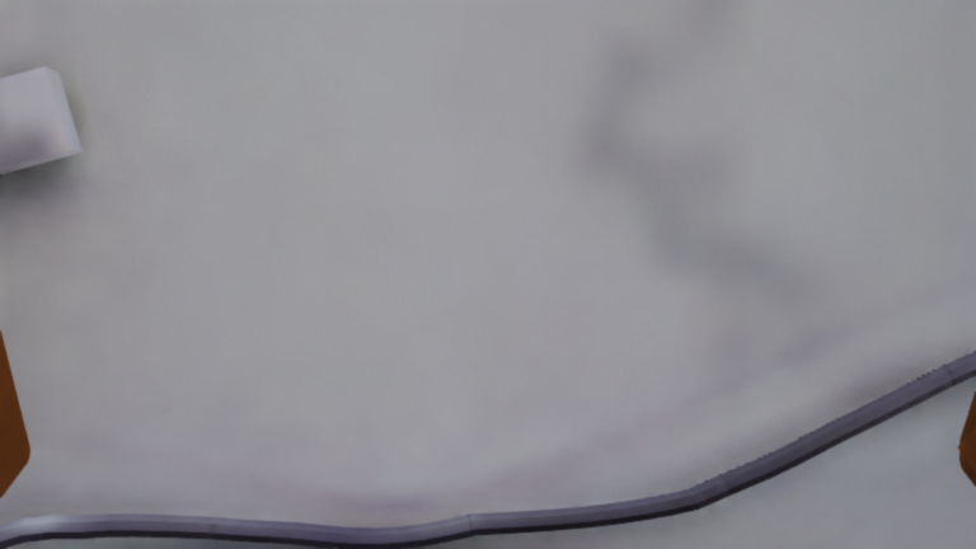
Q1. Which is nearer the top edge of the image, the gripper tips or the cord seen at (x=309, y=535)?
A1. The gripper tips are nearer the top of the image than the cord seen at (x=309, y=535).

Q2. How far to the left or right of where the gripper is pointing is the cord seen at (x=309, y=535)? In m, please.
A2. Maybe 0.026m left.

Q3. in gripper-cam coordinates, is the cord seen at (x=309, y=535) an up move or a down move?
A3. Down, in the image.

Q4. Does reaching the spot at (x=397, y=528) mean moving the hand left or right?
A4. I'm going with left.

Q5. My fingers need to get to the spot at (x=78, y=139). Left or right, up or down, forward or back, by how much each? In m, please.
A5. Travel 0.057m left, 0.002m up and 0.062m forward.

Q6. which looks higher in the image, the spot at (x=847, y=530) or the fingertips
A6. In the image, the fingertips appear higher than the spot at (x=847, y=530).

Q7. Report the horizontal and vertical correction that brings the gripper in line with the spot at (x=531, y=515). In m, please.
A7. Shift 0.006m right and 0.049m down.

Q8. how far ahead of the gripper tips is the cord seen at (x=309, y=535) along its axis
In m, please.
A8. The cord seen at (x=309, y=535) is 0.043m ahead.

